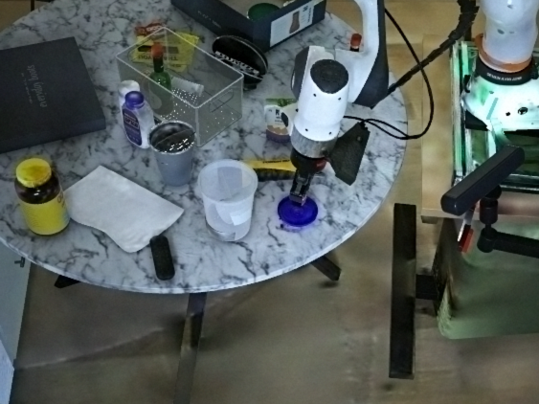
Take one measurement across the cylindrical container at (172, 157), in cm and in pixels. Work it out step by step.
Physical size ≈ 14.2 cm
Edge pixels: (172, 120), (172, 186)
Size in pixels = 186 - 120 = 66 px
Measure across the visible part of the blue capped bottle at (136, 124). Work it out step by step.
Physical size ≈ 7.2 cm
Edge pixels: (123, 126), (155, 123)
Size in pixels = √((155 - 123)² + (126 - 123)²) = 32 px
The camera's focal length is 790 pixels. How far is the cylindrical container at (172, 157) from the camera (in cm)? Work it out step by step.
Depth = focal length · physical size / size in pixels = 790 · 14.2 / 66 = 170.0 cm
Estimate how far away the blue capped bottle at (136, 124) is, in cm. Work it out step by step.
Depth = focal length · physical size / size in pixels = 790 · 7.2 / 32 = 177.8 cm
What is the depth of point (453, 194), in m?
1.143
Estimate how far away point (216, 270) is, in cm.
156.4
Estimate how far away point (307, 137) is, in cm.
145.3
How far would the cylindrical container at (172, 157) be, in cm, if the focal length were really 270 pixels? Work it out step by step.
Depth = focal length · physical size / size in pixels = 270 · 14.2 / 66 = 58.1 cm
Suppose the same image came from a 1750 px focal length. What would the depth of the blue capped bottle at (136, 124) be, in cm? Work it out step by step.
Depth = focal length · physical size / size in pixels = 1750 · 7.2 / 32 = 393.8 cm
